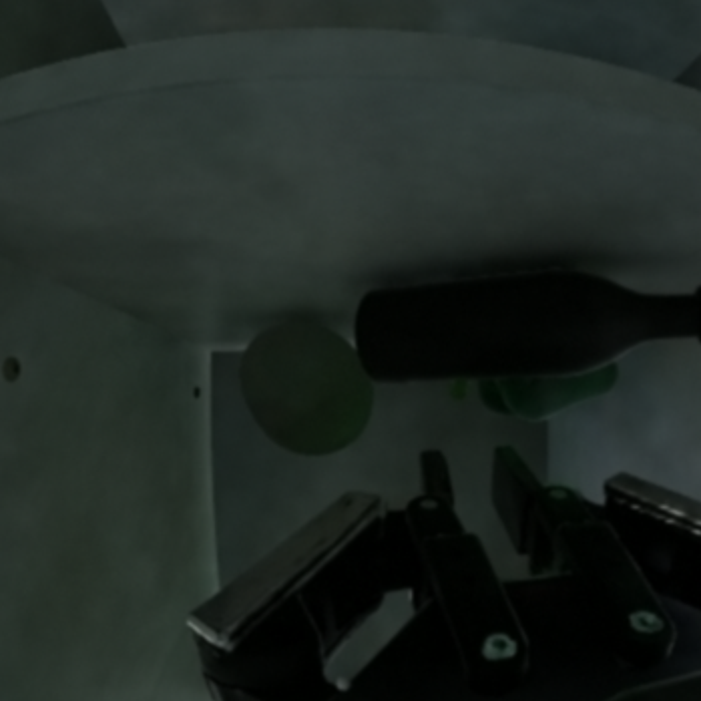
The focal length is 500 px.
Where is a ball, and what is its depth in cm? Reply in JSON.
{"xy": [332, 388], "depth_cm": 19.8}
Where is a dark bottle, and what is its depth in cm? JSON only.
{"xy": [503, 338], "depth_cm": 13.1}
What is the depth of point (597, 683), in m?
0.066
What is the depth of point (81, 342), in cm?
14.8
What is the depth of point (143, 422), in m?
0.205
